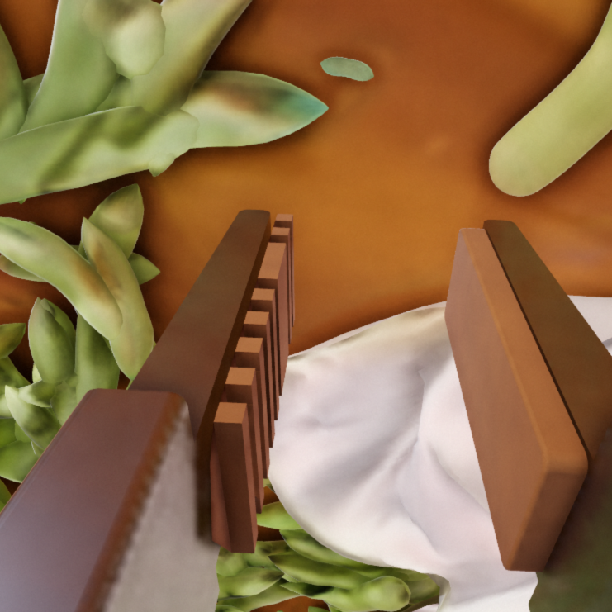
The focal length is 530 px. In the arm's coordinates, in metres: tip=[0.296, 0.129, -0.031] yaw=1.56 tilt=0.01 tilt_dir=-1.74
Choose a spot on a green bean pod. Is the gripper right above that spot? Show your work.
Green bean pod: pixel (600, 78)
Going straight down, the gripper lands at: (369, 166)
Offset right in the picture ≈ 0.037 m
Offset up in the picture ≈ 0.020 m
Picture right, in the arm's axes = (cos(yaw), sin(yaw)) = (cos(1.56), sin(1.56)) = (0.011, 1.000)
Picture up, in the arm's axes = (-sin(yaw), cos(yaw)) = (-1.000, 0.011)
Move = offset right × picture right + offset up × picture up = 0.037 × (0.011, 1.000) + 0.020 × (-1.000, 0.011) = (-0.020, 0.037) m
Target = tip + move = (0.296, 0.129) + (-0.020, 0.037) = (0.276, 0.166) m
Length of the move = √((-0.020)² + 0.037²) = 0.042 m
Lined up (within 0.02 m)? 0.042 ≥ 0.02, so no
